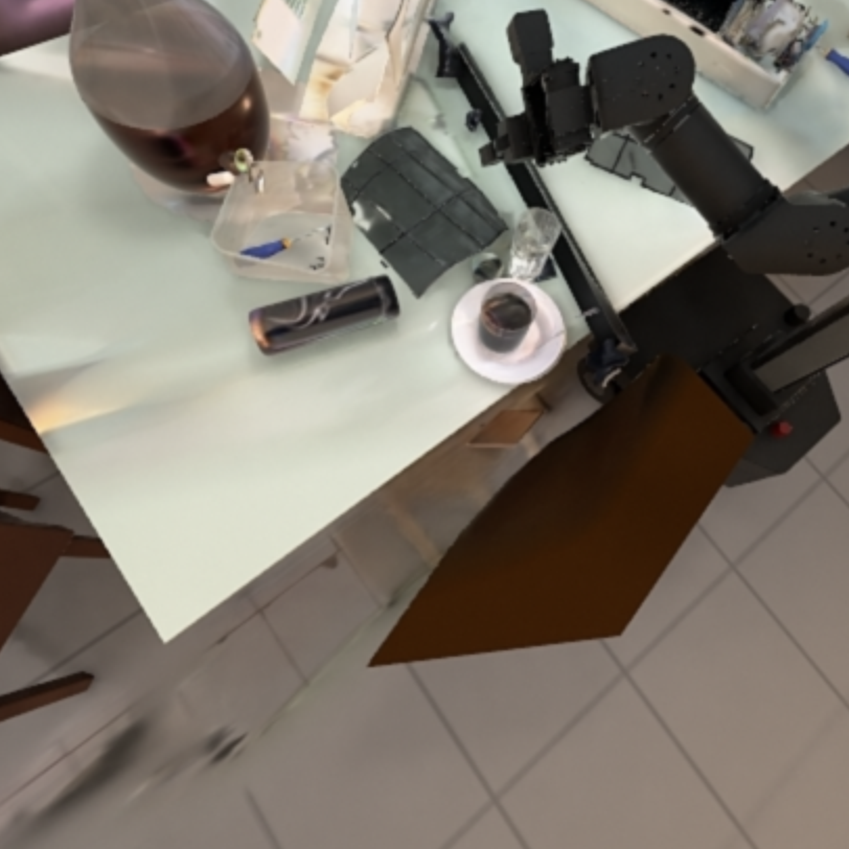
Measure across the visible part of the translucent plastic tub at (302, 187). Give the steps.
Actual size ~ 19.0 cm
Edge pixels: (278, 280), (287, 161)
Size in pixels = sqrt((287 - 278)**2 + (280 - 161)**2) = 119 px
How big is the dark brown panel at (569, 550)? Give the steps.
Actual size ~ 74.3 cm
Edge pixels: (477, 654), (711, 391)
Size in pixels = sqrt((711 - 477)**2 + (654 - 391)**2) = 352 px
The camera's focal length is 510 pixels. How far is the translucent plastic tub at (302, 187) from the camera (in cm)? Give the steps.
Depth = focal length * actual size / size in pixels = 510 * 19.0 / 119 = 81.4 cm
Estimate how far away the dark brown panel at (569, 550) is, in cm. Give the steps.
Depth = focal length * actual size / size in pixels = 510 * 74.3 / 352 = 107.7 cm
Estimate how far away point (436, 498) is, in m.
1.493
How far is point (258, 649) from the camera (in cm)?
131.6
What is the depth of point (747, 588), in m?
1.508
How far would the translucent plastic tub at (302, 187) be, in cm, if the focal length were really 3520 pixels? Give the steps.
Depth = focal length * actual size / size in pixels = 3520 * 19.0 / 119 = 562.0 cm
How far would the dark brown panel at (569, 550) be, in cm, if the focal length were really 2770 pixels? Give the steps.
Depth = focal length * actual size / size in pixels = 2770 * 74.3 / 352 = 584.7 cm
